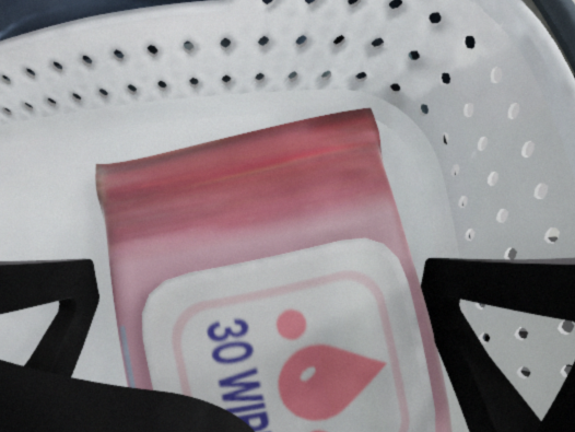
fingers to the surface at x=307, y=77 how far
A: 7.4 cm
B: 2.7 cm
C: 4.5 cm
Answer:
A
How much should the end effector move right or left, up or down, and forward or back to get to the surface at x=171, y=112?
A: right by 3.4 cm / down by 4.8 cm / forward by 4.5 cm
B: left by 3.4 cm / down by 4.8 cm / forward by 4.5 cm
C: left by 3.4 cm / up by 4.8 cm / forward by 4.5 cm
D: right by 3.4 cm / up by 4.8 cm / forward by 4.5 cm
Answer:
C
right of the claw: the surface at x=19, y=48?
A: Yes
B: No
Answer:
B
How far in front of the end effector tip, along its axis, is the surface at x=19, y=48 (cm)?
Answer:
1.5 cm
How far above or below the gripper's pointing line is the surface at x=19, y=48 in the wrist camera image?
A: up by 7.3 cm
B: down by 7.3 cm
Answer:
A
